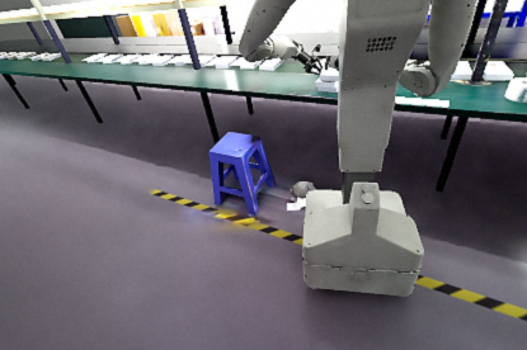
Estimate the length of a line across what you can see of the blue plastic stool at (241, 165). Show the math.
Actual size ≈ 49.2 cm
Endpoints: (238, 133), (247, 206)
Size in the image = √((247 - 238)² + (206 - 133)²) = 74 px
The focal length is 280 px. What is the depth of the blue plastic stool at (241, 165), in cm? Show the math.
Distance = focal length · actual size / size in the image = 280 · 49.2 / 74 = 186.2 cm
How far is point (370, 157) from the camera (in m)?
1.14
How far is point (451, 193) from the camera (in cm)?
180.5
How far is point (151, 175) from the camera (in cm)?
243.6
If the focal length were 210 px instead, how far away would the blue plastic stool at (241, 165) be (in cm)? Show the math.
Distance = focal length · actual size / size in the image = 210 · 49.2 / 74 = 139.6 cm
